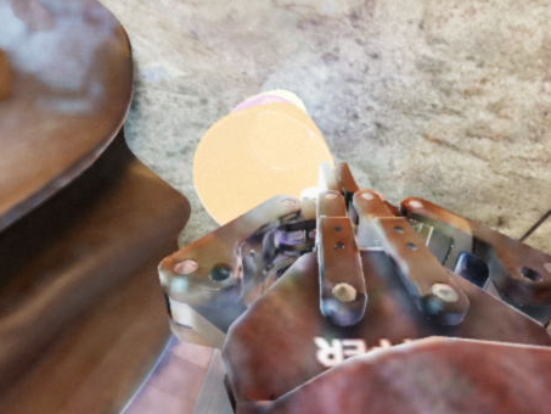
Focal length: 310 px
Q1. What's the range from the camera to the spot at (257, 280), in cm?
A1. 11.7

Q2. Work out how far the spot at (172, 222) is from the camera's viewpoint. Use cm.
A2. 41.9

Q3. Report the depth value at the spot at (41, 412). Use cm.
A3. 27.5

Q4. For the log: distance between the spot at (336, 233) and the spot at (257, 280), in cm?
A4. 3.8

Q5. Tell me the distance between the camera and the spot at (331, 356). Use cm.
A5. 6.8

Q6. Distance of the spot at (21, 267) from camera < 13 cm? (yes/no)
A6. No

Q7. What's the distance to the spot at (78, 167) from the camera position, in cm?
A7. 30.1

